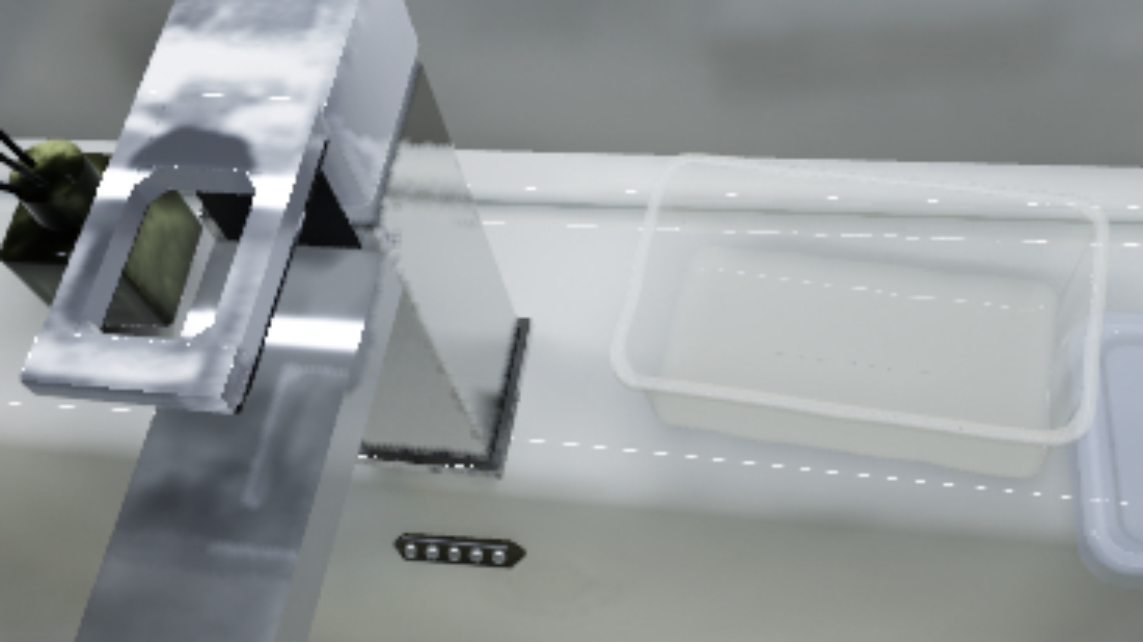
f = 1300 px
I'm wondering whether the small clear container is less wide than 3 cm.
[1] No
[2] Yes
1
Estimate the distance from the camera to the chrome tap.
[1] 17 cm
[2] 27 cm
2
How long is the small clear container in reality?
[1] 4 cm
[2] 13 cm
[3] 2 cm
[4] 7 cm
2
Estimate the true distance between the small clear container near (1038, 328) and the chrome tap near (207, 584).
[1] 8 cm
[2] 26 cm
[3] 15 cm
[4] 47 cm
2
